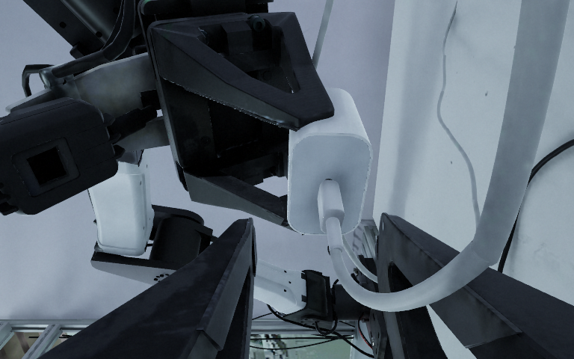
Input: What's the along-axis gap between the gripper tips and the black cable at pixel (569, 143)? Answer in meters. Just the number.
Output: 0.110
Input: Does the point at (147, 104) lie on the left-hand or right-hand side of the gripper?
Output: left
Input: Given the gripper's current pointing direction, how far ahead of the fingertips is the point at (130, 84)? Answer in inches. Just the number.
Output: 3.7
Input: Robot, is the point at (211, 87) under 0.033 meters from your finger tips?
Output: No.
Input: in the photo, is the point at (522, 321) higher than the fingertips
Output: No.
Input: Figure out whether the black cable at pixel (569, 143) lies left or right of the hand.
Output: right
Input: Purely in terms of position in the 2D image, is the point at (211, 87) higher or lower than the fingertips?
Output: Higher.
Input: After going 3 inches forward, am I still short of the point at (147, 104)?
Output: Yes.
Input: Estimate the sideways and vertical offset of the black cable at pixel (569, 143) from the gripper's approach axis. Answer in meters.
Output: right 0.161 / down 0.019
